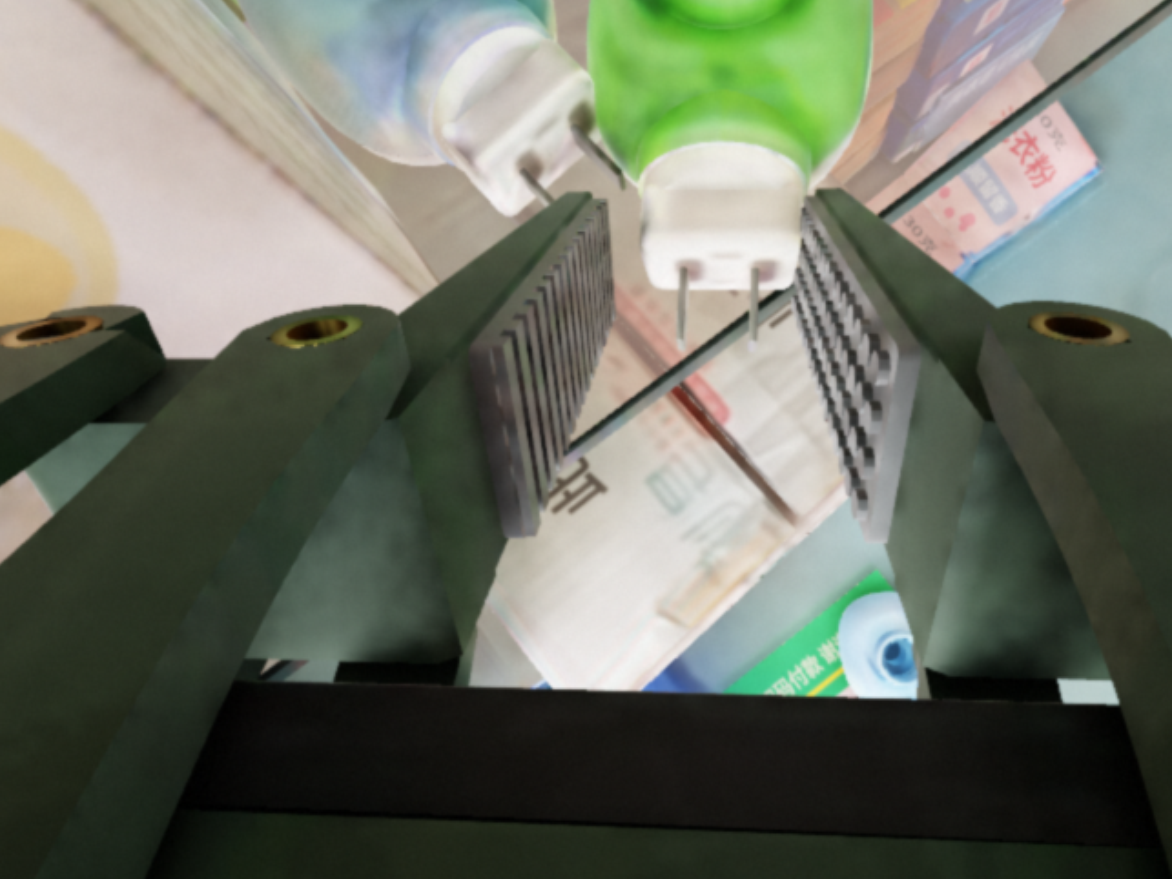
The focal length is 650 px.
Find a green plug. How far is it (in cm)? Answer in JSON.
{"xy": [715, 77], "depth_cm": 10.4}
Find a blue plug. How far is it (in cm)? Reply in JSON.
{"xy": [354, 37], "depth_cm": 11.0}
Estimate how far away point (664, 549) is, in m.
0.223
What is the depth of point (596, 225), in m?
0.103
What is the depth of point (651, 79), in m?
0.106
